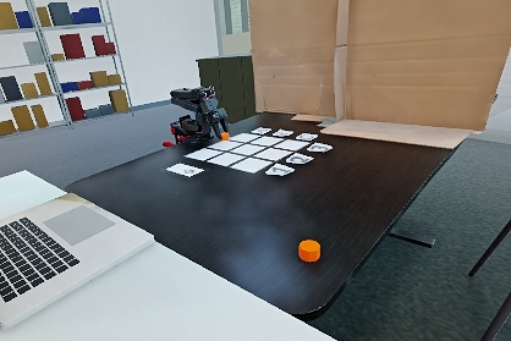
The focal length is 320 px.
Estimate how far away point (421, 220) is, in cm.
183.9
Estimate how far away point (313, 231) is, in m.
0.566
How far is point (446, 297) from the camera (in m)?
1.319
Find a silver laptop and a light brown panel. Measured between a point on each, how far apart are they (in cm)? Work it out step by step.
Silver laptop: pixel (16, 287), depth ≈ 47.2 cm
Light brown panel: pixel (386, 32), depth ≈ 99.0 cm
Offset across the image ≈ 105.2 cm
Depth offset = 99.0 − 47.2 = 51.8 cm
Distance = √(offset across the image² + depth offset²) = √(105.2² + 51.8²) = 117.3 cm
